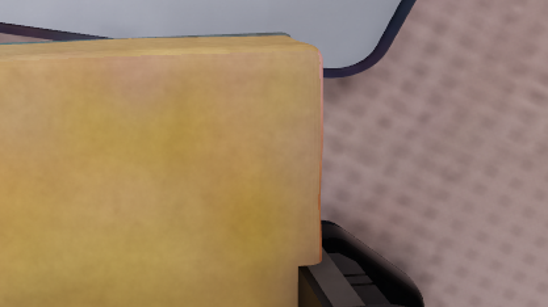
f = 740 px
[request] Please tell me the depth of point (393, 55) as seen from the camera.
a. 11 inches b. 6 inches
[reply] a.
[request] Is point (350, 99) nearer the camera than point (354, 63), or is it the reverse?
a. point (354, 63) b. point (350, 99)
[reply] a.
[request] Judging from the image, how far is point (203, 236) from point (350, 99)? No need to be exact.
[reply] 6 inches.
